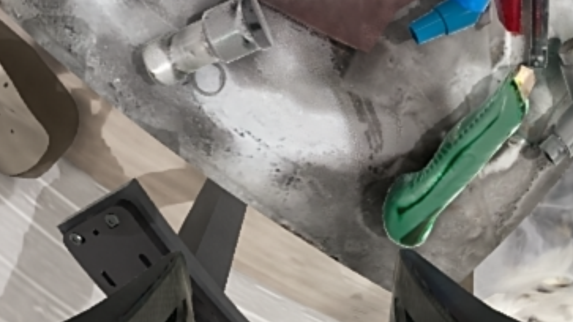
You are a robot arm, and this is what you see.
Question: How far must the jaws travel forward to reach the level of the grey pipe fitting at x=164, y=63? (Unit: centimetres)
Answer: 12.8 cm.

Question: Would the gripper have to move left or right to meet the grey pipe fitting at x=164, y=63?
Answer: Left.

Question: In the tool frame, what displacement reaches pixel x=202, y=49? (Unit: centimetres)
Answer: Left 4.6 cm; up 2.8 cm; forward 13.0 cm.

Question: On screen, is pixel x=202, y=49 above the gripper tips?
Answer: Yes.

